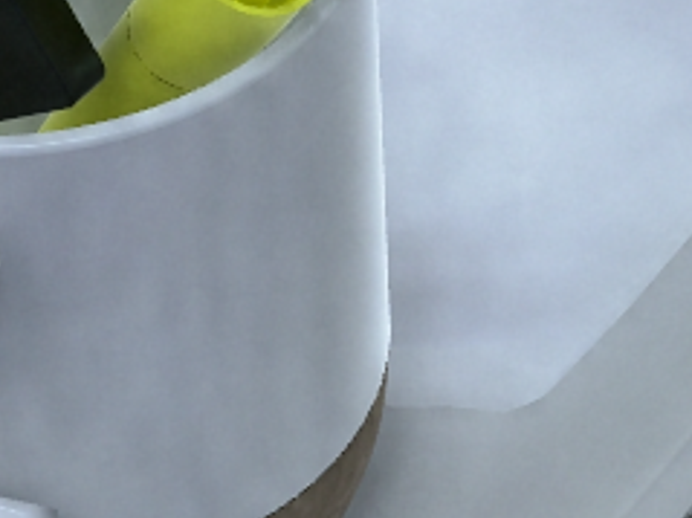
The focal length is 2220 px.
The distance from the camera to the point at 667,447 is 14.4 inches.
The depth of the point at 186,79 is 10.9 inches.
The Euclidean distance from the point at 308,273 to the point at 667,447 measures 3.8 inches.
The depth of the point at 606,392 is 14.8 inches.
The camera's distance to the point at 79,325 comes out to 11.0 inches.
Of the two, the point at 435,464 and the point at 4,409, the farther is the point at 435,464.
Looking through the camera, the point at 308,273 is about 11.6 inches away.
